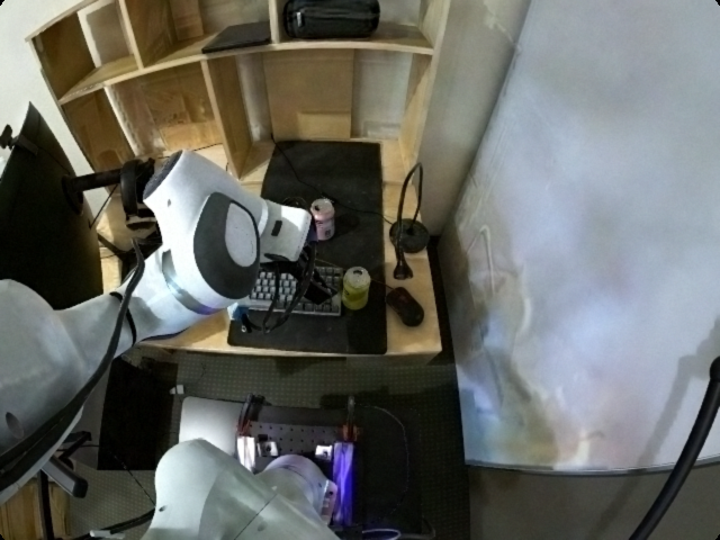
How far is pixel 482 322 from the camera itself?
3.944 feet

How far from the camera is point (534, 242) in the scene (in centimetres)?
83.3

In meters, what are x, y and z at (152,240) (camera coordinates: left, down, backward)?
(0.266, -0.038, -0.331)

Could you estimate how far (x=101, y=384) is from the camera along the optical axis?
0.86m

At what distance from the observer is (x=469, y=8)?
27.19 inches

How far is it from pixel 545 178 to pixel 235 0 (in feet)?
3.61

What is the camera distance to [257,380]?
1377 mm

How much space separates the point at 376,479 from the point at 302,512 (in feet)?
1.35

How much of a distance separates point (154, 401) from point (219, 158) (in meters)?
1.19

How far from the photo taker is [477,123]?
3.591 ft

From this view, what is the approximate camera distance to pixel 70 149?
0.98 m

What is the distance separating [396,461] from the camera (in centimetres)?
62.1

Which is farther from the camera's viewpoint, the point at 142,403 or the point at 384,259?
the point at 142,403

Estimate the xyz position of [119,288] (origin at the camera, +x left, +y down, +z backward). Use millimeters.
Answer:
(257, 20, -259)

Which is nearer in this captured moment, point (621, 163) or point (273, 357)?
point (621, 163)

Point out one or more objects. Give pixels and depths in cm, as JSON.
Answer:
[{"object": "black desk lamp", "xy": [411, 241], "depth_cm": 87.9}, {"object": "yellow can", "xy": [359, 277], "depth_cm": 69.2}, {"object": "black computer mouse", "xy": [410, 306], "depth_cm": 75.5}]

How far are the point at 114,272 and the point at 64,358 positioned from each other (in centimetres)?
94.1

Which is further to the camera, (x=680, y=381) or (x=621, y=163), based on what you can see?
(x=621, y=163)
